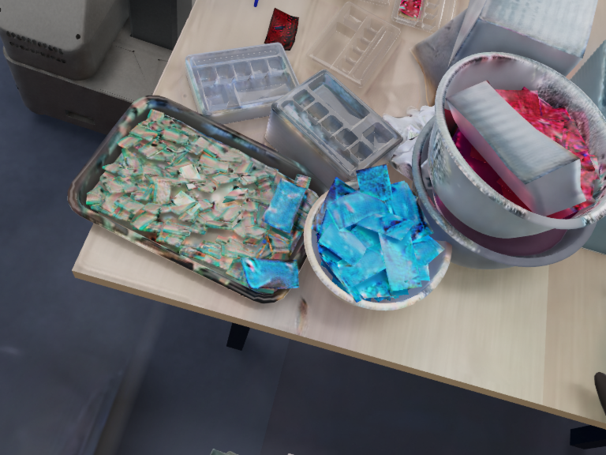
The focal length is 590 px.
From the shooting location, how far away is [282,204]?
780 mm

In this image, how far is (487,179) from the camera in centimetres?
69.7

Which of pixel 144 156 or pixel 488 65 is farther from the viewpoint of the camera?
pixel 144 156

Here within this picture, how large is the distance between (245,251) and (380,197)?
0.183 meters

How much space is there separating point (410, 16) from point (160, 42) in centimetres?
72.6

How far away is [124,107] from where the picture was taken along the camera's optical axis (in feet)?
4.658

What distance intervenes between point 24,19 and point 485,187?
1.132m

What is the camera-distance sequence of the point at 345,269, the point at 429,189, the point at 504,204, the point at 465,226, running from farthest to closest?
the point at 429,189, the point at 465,226, the point at 345,269, the point at 504,204

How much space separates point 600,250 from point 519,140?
351 millimetres

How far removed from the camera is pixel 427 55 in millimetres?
939

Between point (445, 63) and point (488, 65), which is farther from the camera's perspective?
point (445, 63)

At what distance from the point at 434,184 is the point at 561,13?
0.899 feet

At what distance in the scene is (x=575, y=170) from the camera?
1.968ft

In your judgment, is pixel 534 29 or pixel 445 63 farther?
pixel 445 63

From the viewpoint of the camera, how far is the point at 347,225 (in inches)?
28.09

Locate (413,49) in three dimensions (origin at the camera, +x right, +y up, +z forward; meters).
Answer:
(0.180, 0.291, 0.962)

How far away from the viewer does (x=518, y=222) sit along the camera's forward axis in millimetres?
648

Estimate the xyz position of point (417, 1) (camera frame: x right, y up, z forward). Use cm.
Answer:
(19.7, 38.7, 101.0)

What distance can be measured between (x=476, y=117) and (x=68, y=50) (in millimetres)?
1013

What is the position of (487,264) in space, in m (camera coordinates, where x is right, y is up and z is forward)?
(0.236, -0.047, 0.752)

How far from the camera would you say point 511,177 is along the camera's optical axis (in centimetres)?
63.6

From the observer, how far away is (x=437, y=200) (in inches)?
29.66

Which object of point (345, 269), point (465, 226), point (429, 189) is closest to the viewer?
point (345, 269)
